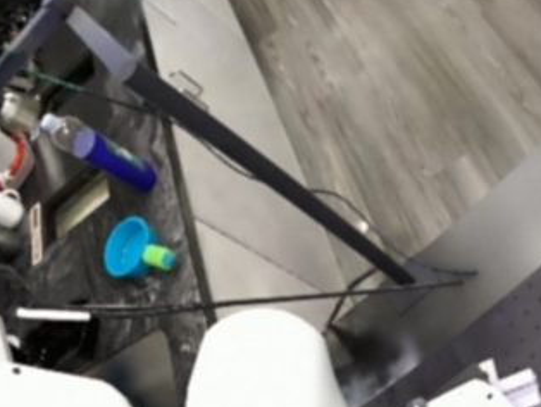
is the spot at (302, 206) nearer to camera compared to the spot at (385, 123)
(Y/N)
Y.
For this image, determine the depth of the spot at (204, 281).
1.060 metres from the camera.
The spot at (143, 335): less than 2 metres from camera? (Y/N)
Y.
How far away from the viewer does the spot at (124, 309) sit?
About 0.486 metres.
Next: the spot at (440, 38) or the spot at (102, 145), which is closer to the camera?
Looks like the spot at (102, 145).
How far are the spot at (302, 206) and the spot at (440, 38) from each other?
About 1.656 metres.
